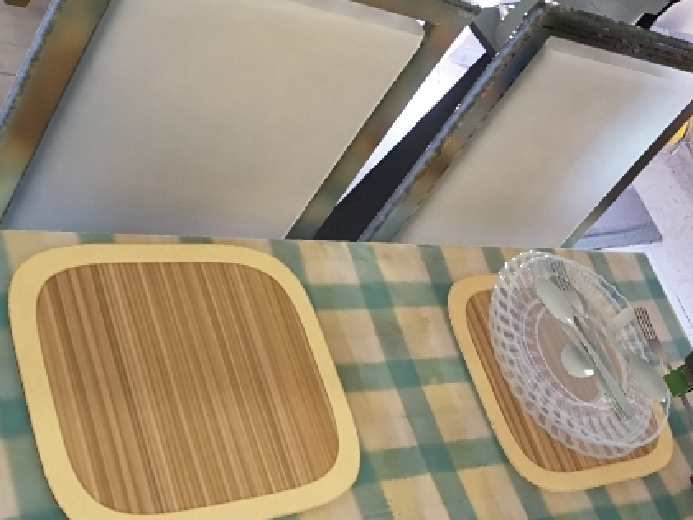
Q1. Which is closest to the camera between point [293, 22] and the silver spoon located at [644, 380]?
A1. The nearer one is point [293, 22].

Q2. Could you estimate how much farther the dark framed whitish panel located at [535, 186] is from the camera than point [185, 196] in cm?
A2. Something like 23.5 centimetres.

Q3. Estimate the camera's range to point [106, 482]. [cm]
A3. Close to 79.3 centimetres.

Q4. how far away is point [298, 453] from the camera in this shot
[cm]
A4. The camera is 89.8 centimetres from point [298, 453].

